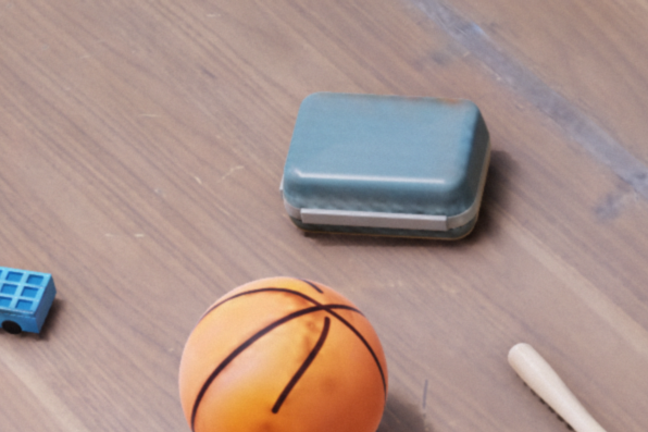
Quick one: is the teal case @ (x=427, y=159) under 0.049m wide?
nope
